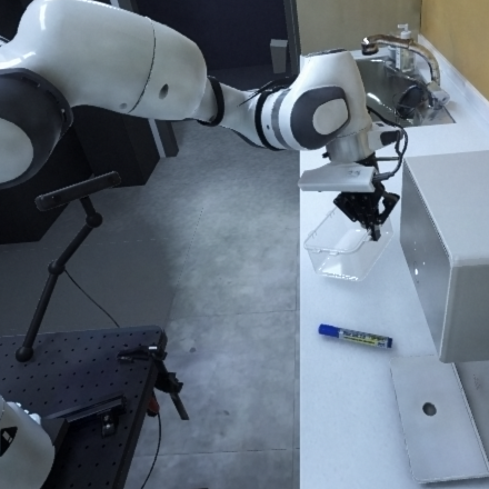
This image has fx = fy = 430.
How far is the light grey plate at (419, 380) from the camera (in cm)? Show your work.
Physical size ~ 16.7 cm
Edge pixels: (426, 355), (451, 476)
Size in the image = sqrt((451 - 426)**2 + (476 - 355)**2) = 124 px
Distance = focal length * physical size / size in the image = 430 * 16.7 / 124 = 57.9 cm
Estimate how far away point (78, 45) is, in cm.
40.7
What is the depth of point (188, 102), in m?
0.495
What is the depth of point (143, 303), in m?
2.046
